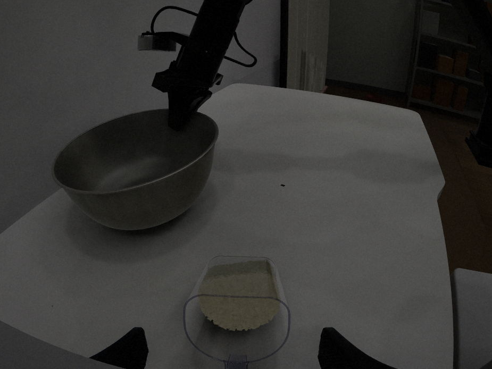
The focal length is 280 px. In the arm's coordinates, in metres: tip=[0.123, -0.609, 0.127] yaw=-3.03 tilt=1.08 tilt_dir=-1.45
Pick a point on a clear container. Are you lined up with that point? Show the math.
Clear container: pixel (254, 348)
Spot straight below the gripper: below the picture
Error right in the picture ≈ 0.013 m
Error up in the picture ≈ 0.017 m
Picture right, in the arm's axes = (cos(yaw), sin(yaw)) = (cos(-3.03), sin(-3.03)) = (-0.994, -0.111)
Picture up, in the arm's axes = (-sin(yaw), cos(yaw)) = (0.111, -0.994)
Move = error right × picture right + error up × picture up = 0.013 × (-0.994, -0.111) + 0.017 × (0.111, -0.994) = (-0.011, -0.018) m
Target = tip + move = (0.123, -0.609) + (-0.011, -0.018) = (0.112, -0.627) m
Length of the move = √((-0.011)² + (-0.018)²) = 0.021 m
Lined up (within 0.02 m)? 0.021 ≥ 0.02, so no
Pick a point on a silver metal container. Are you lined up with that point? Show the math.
Silver metal container: pixel (166, 170)
Spot straight below the gripper: below the picture
Error right in the picture ≈ -0.115 m
Error up in the picture ≈ 0.295 m
Picture right, in the arm's axes = (cos(yaw), sin(yaw)) = (cos(-3.03), sin(-3.03)) = (-0.994, -0.111)
Picture up, in the arm's axes = (-sin(yaw), cos(yaw)) = (0.111, -0.994)
Move = error right × picture right + error up × picture up = -0.115 × (-0.994, -0.111) + 0.295 × (0.111, -0.994) = (0.147, -0.280) m
Target = tip + move = (0.123, -0.609) + (0.147, -0.280) = (0.270, -0.889) m
Length of the move = √(0.147² + (-0.280)²) = 0.316 m
Lined up (within 0.02 m)? 0.316 ≥ 0.02, so no
